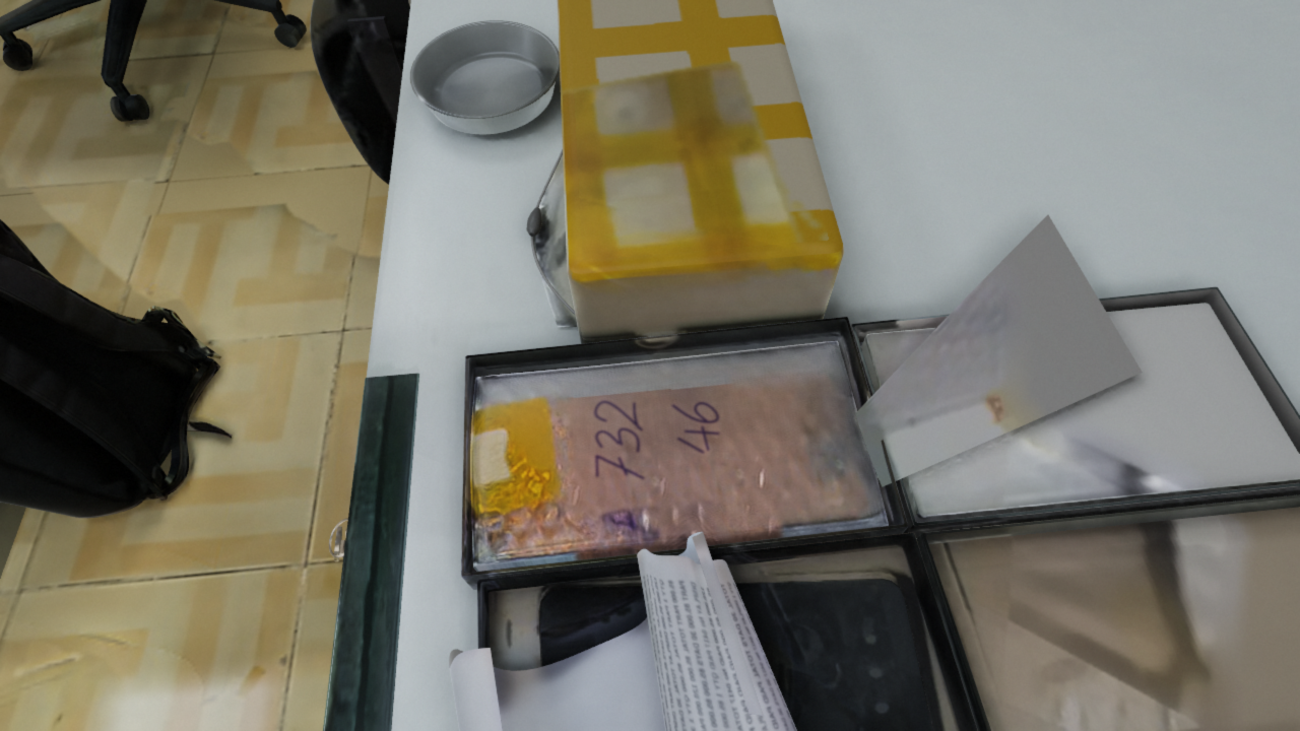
Along the camera's viewing axis, the black backpack @ (142, 389) is 109.2 cm out.
The grey dish @ (466, 65) appears at a camera distance of 46.0 cm.
Along the camera's viewing axis, the thin angular sheet @ (1041, 347) is 32.6 cm out.
The real-world width of the grey dish @ (466, 65) is close to 8.7 cm.
